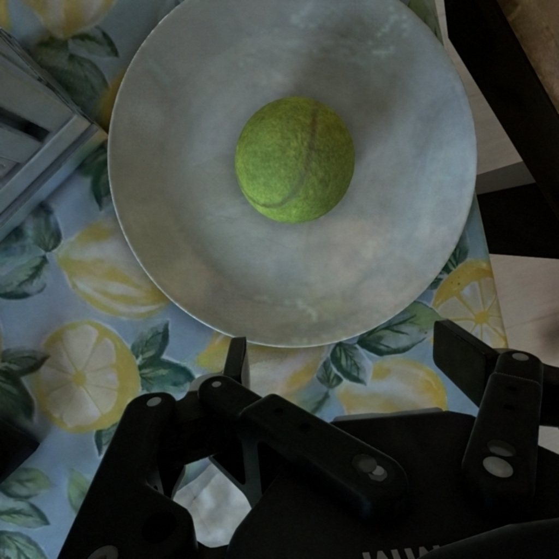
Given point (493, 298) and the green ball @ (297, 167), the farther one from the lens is point (493, 298).
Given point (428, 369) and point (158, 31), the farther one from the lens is point (428, 369).
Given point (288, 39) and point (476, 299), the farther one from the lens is point (476, 299).
